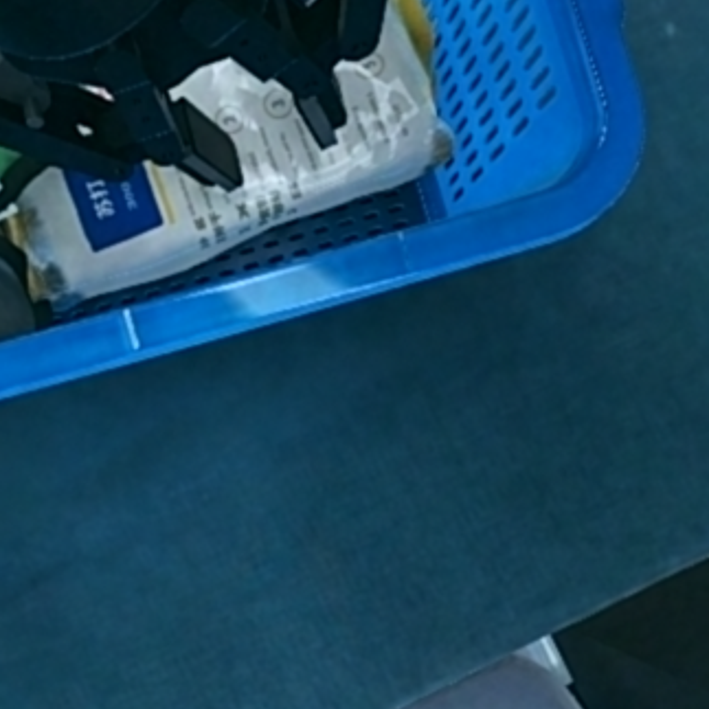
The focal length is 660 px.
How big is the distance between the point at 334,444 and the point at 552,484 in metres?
0.10

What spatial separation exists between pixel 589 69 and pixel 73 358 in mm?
187

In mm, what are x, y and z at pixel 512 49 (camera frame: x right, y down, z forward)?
(51, -103, 273)

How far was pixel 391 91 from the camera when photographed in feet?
0.97

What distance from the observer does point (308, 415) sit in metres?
0.31

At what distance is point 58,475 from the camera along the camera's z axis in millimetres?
291

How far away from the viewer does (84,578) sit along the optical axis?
282mm

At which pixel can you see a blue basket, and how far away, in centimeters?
(560, 141), 25.7 centimeters

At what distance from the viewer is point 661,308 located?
345 millimetres

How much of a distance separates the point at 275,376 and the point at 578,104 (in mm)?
156

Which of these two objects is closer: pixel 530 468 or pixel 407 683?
pixel 407 683

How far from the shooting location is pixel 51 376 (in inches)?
7.81

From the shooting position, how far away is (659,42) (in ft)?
1.23

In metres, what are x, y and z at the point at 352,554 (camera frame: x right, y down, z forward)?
(-0.004, 0.097, 0.301)

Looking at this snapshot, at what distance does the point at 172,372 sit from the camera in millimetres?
309

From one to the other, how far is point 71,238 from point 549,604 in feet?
0.88
